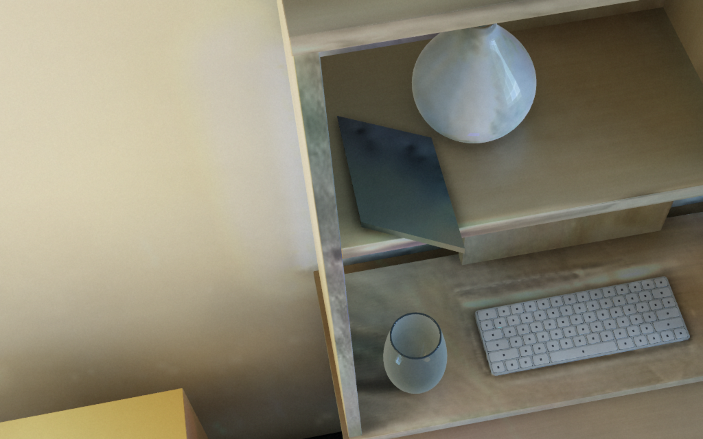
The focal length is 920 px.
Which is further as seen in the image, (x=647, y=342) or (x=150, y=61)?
(x=647, y=342)

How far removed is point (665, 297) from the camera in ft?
4.219

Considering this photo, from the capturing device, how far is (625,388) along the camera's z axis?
1.225 metres

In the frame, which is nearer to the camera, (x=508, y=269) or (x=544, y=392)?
(x=544, y=392)

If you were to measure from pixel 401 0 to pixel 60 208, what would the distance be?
0.677 metres

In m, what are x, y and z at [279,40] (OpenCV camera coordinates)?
(-0.076, -0.188, 0.966)

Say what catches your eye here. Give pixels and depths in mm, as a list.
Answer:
- white keyboard (587, 318): 1274 mm
- white vase (480, 87): 799 mm
- notebook (383, 157): 863 mm
- glass container (412, 343): 1257 mm

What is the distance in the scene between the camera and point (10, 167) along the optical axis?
3.470 ft

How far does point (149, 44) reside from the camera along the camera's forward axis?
0.939 meters

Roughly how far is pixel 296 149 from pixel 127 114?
21.1 centimetres

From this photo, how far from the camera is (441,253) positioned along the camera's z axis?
1.373m

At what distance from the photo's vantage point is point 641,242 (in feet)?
4.417

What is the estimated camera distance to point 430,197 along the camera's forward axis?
0.833 m

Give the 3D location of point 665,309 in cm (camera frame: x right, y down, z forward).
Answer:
(43.4, 12.5, 127.6)

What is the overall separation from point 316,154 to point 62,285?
2.321 feet

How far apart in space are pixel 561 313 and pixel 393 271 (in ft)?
0.804

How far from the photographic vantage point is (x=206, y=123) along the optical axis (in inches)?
41.49

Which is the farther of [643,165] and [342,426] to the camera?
[342,426]
